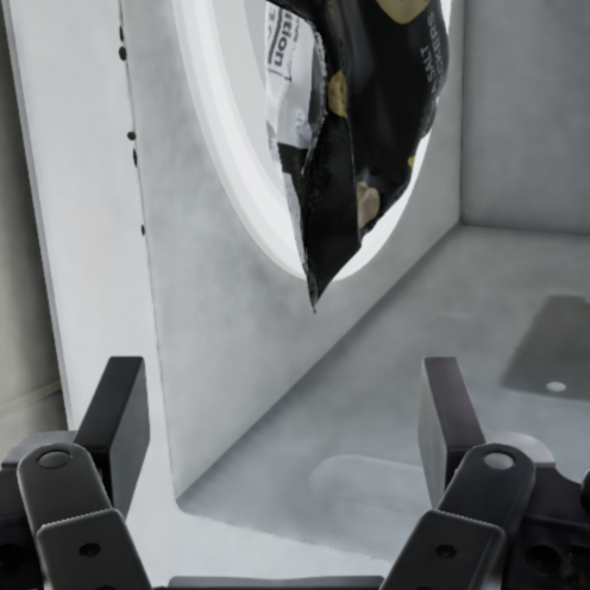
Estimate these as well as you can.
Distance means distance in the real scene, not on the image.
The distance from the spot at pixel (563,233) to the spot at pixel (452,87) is 4.5 inches.
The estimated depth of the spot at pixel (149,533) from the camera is 11.9 inches.
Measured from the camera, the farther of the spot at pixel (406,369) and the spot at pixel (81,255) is the spot at pixel (406,369).
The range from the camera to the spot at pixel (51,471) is 5.6 inches.
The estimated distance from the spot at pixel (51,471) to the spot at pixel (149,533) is 6.6 inches.
